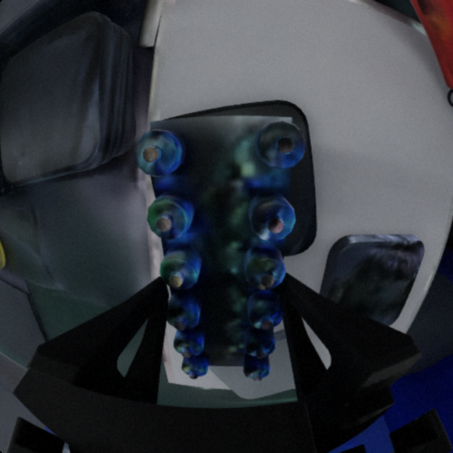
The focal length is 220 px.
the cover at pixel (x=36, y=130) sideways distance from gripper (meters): 0.130 to the left
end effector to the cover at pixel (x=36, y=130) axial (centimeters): 3.7
